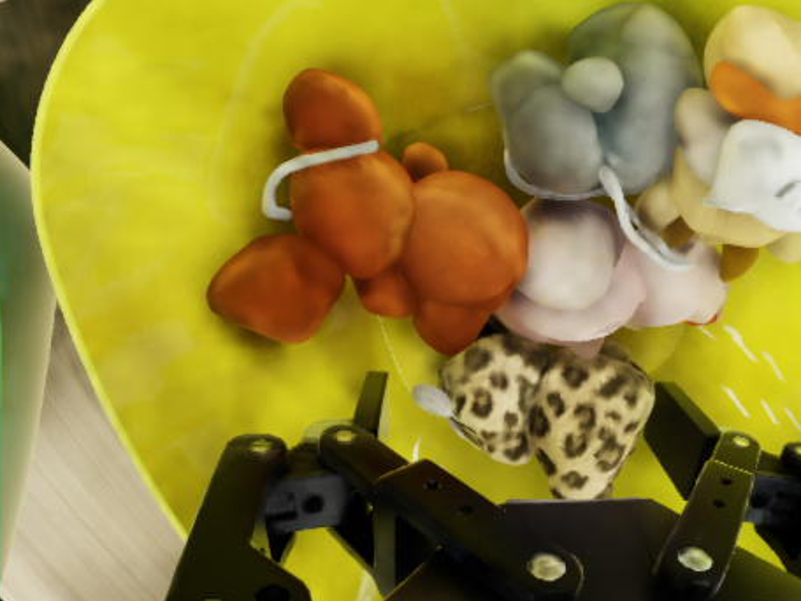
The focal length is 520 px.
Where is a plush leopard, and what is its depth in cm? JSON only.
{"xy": [564, 422], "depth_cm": 13.9}
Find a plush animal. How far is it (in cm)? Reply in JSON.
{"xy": [743, 153], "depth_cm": 8.5}
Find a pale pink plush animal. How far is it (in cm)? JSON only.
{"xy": [629, 275], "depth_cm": 12.9}
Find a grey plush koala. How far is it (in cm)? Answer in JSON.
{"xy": [613, 78], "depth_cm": 9.8}
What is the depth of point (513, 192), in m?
0.153
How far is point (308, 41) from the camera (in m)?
0.104
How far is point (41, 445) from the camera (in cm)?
20.0
